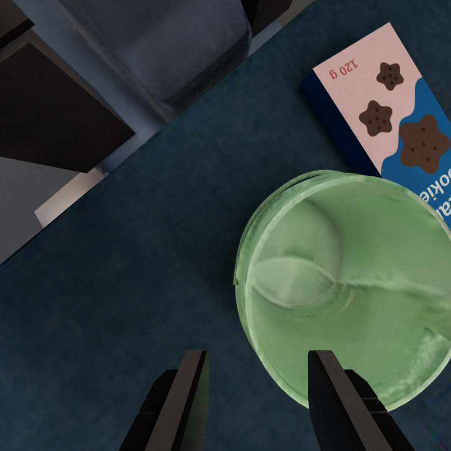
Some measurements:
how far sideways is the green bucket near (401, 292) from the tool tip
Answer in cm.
It comes to 12.2cm right.

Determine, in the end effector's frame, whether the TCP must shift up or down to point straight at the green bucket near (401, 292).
Go down.

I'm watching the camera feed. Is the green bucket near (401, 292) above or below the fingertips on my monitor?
In the photo, the green bucket near (401, 292) is above the fingertips.

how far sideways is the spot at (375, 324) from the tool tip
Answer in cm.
It comes to 10.3cm right.

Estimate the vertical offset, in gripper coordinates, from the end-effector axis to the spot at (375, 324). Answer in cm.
Move 4.6cm down.

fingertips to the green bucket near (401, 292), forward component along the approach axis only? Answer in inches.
Around 4.9in forward.

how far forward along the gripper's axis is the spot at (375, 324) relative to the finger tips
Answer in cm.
Roughly 12.8cm ahead of the tips.

